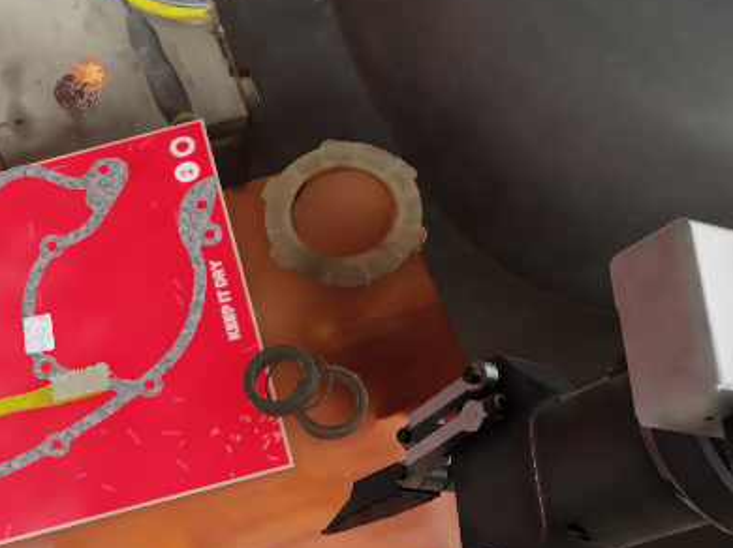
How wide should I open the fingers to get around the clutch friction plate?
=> 3.6 inches
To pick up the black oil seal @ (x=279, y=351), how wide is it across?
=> 1.6 inches
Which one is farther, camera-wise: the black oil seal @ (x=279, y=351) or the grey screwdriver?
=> The grey screwdriver
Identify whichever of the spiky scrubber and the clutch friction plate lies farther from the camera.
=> The spiky scrubber
